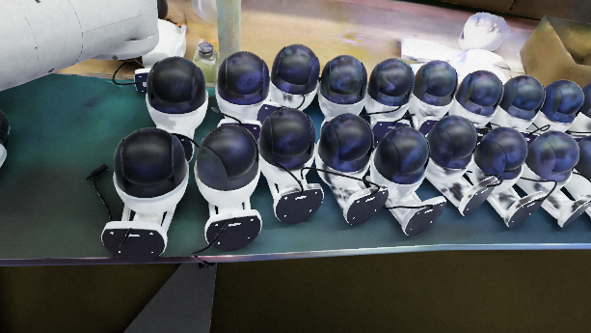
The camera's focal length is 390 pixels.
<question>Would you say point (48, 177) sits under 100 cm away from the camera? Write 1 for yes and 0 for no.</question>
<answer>1</answer>
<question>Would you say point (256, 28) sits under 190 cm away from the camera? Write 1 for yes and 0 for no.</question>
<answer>1</answer>
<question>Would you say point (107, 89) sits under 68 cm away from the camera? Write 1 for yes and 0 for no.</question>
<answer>0</answer>
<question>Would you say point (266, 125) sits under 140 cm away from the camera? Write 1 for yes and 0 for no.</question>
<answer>1</answer>
